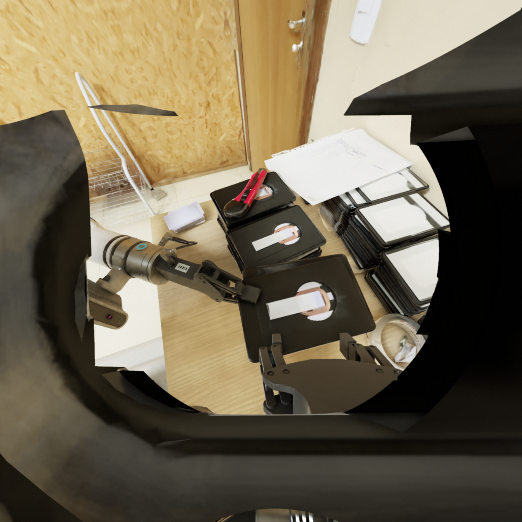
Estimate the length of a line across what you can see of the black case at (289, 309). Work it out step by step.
Real size: about 15.1 cm
Opposite edges: (241, 323), (358, 291)
Apparent size = sqrt((358 - 241)^2 + (323 - 291)^2) = 121 px
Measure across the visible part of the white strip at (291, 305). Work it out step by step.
Real size: about 6.9 cm
Opposite edges: (268, 311), (322, 298)
Apparent size = sqrt((322 - 268)^2 + (311 - 298)^2) = 56 px
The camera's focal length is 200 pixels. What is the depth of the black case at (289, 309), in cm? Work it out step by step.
Distance from the camera = focal length * real size / apparent size = 200 * 15.1 / 121 = 25.0 cm
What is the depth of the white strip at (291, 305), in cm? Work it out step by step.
Distance from the camera = focal length * real size / apparent size = 200 * 6.9 / 56 = 24.6 cm
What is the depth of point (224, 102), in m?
1.442
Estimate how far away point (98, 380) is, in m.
0.015
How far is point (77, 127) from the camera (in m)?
1.277
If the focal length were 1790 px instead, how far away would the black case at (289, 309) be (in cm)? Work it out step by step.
Distance from the camera = focal length * real size / apparent size = 1790 * 15.1 / 121 = 223.4 cm
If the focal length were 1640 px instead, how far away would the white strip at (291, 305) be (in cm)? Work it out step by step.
Distance from the camera = focal length * real size / apparent size = 1640 * 6.9 / 56 = 202.1 cm
